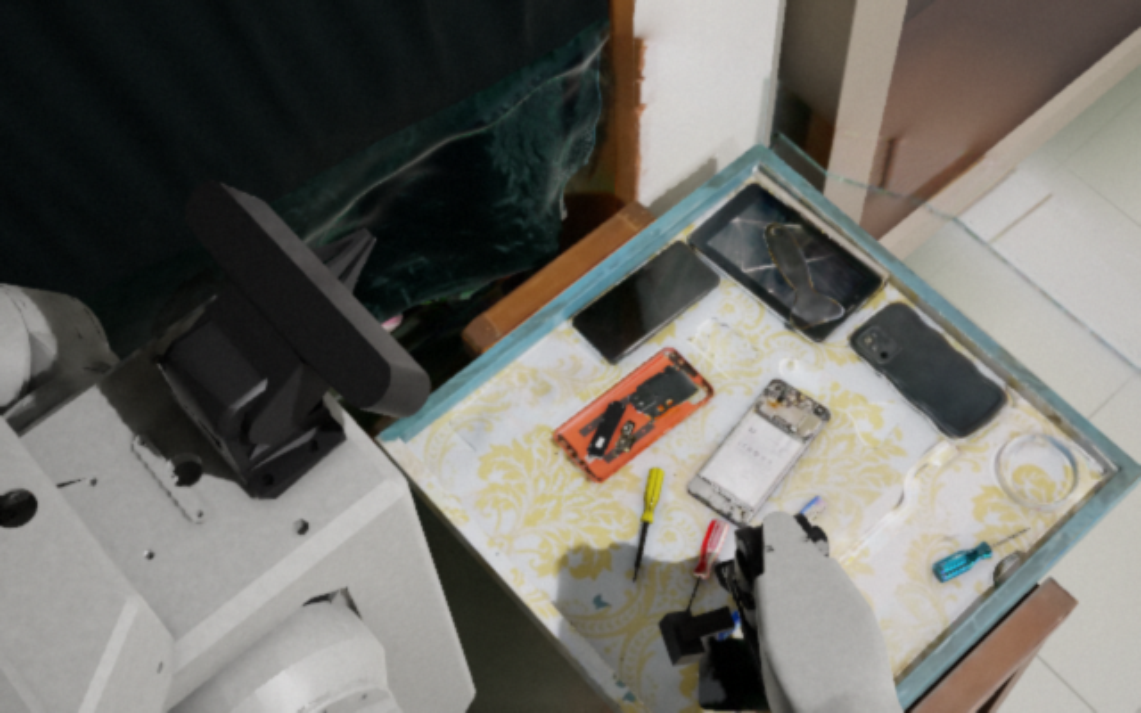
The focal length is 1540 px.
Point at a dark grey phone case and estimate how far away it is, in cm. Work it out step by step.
Pixel: (943, 373)
Edges: (870, 317), (987, 424)
Span in pixels = √((987 - 870)² + (424 - 317)²) = 159 px
True span ≈ 17.0 cm
Distance = focal length × true span / span in pixels = 1540 × 17.0 / 159 = 164.7 cm
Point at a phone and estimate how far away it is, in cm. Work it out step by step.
Pixel: (740, 492)
Edges: (731, 430), (787, 474)
Span in pixels = √((787 - 731)² + (474 - 430)²) = 71 px
True span ≈ 7.6 cm
Distance = focal length × true span / span in pixels = 1540 × 7.6 / 71 = 164.8 cm
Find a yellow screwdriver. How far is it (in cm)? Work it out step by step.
Pixel: (653, 494)
Edges: (634, 582), (657, 467)
Span in pixels = √((657 - 634)² + (582 - 467)²) = 117 px
True span ≈ 12.4 cm
Distance = focal length × true span / span in pixels = 1540 × 12.4 / 117 = 163.2 cm
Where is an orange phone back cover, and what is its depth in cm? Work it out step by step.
Pixel: (573, 428)
Edges: (574, 459), (692, 367)
Span in pixels = √((692 - 574)² + (459 - 367)²) = 150 px
True span ≈ 16.7 cm
Distance = focal length × true span / span in pixels = 1540 × 16.7 / 150 = 171.5 cm
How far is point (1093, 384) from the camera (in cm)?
216.2
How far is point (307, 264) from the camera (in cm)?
84.4
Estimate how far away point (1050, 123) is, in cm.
232.3
